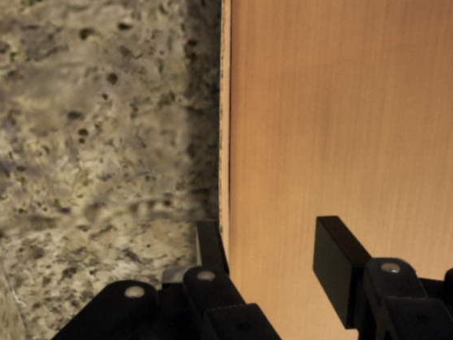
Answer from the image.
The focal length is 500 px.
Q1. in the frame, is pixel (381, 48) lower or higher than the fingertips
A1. Higher.

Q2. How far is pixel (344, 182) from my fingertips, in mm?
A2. Around 167 mm.

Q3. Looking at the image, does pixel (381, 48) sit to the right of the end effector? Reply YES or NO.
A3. YES.

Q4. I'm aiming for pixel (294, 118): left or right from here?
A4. Right.

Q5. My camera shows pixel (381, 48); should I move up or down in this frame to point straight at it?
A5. Up.

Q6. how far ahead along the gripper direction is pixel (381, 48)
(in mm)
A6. Around 146 mm.

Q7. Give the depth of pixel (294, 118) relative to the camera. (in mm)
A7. Around 305 mm.

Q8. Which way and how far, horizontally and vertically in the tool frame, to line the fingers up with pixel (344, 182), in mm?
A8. Right: 79 mm / down: 24 mm.

